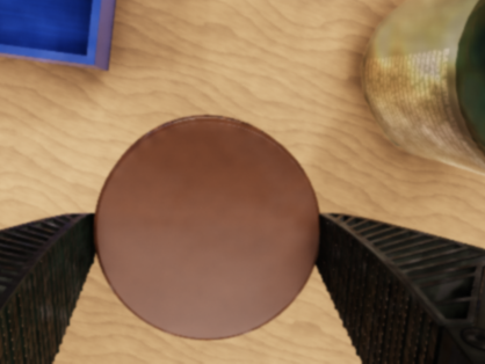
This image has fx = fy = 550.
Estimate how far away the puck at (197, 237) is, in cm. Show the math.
True span: about 5.9 cm
Opposite edges: (127, 308), (286, 149)
Span in the image = sqrt((286 - 127)^2 + (308 - 149)^2) = 225 px
Distance from the camera = focal length * true span / span in the image = 550 * 5.9 / 225 = 14.4 cm
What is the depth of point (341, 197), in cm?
23.3
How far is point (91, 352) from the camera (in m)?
0.242
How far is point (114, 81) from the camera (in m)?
0.226
